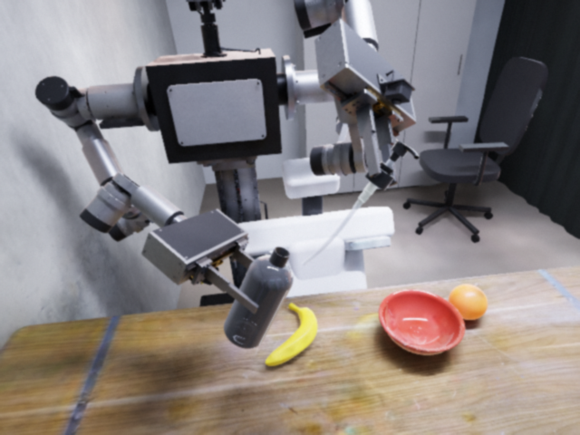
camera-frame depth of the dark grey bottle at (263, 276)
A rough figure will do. 0.50 meters
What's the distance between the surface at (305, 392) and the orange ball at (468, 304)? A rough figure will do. 0.38 meters
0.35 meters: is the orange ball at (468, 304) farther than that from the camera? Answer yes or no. Yes
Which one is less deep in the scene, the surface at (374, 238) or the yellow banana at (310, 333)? The yellow banana at (310, 333)
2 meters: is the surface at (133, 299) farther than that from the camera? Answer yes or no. No
